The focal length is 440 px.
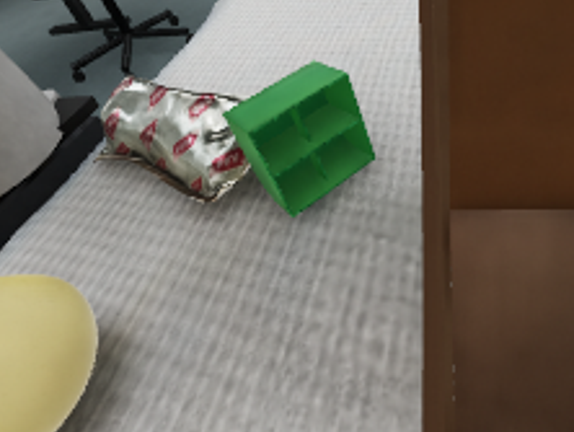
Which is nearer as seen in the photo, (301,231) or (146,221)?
(301,231)

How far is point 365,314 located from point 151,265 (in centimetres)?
13.2

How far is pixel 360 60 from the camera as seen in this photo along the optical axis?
346mm

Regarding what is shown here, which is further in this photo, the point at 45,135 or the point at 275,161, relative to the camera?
the point at 45,135

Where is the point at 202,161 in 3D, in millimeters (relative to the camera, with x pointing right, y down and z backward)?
(-46, -36, -275)

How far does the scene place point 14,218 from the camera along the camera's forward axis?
372 millimetres

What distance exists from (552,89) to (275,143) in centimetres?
15.3

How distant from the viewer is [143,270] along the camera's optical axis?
27.2cm

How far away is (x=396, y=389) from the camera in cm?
18.0

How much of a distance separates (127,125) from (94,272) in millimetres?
103

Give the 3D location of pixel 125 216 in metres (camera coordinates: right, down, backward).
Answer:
(-0.100, -0.004, -0.310)

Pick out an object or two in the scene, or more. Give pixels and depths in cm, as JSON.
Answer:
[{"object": "yellow fruit", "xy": [11, 363], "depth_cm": 18.5}, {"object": "green box", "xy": [321, 107], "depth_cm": 27.0}]

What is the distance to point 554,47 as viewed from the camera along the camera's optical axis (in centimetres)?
13.9

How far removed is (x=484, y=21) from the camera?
0.462 feet

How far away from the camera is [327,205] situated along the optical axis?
0.26 m

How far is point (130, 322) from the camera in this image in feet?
0.82

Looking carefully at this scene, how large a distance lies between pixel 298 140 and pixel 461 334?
5.31 inches
